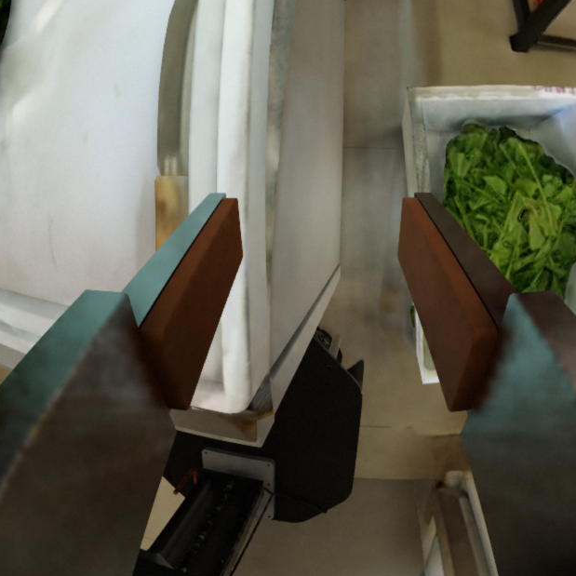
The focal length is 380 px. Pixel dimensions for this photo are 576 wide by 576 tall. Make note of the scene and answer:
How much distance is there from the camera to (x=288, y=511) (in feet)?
2.757

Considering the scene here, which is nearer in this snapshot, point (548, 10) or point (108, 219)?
point (108, 219)

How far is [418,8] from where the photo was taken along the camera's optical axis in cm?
83.0

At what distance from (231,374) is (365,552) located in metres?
0.915

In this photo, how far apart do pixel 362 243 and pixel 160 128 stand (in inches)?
33.75

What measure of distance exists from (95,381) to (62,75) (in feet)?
0.804

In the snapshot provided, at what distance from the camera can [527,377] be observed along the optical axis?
0.033 m

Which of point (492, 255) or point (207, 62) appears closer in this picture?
point (207, 62)

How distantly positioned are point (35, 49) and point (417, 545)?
3.791 ft

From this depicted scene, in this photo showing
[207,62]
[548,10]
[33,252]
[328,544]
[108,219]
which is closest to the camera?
[207,62]

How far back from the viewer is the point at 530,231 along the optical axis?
2.276ft

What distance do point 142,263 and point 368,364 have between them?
92.3cm

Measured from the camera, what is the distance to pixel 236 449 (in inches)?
32.72

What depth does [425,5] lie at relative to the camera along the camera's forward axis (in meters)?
0.822

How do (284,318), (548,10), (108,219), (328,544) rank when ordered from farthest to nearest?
(328,544) → (548,10) → (284,318) → (108,219)

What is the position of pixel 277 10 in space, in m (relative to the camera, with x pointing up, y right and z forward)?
(0.142, -0.007, 0.161)

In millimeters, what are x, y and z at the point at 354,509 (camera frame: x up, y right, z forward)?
(-648, 179, 977)

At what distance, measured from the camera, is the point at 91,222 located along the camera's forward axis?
21.2 cm

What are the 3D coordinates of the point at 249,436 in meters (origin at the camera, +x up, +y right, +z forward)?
(-0.107, -0.028, 0.261)

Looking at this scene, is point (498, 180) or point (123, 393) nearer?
point (123, 393)

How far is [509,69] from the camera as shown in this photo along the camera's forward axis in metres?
0.812

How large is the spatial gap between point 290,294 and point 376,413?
2.715ft

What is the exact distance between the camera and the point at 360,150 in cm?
94.7
